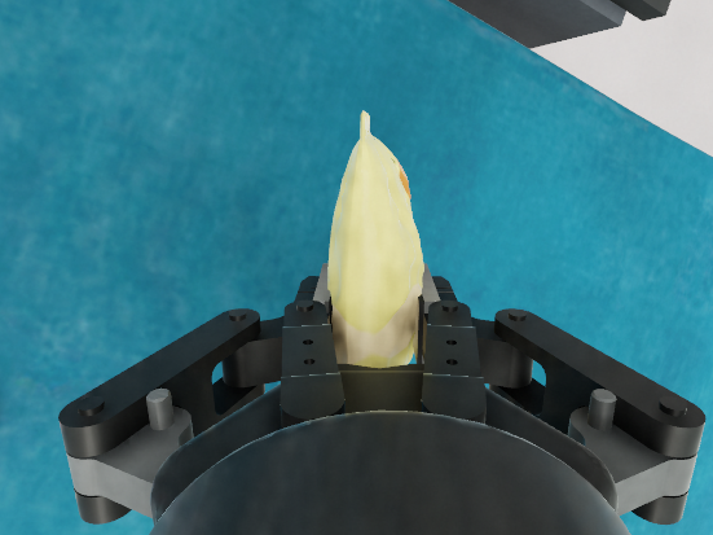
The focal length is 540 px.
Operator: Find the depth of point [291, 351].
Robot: ~12.4 cm
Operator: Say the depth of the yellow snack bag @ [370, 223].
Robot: ~14.3 cm
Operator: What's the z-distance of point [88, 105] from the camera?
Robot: ~24.0 cm
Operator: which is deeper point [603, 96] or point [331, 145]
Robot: Point [603, 96]
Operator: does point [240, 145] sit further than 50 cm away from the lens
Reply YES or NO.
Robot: NO
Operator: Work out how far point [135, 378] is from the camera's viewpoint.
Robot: ~12.3 cm
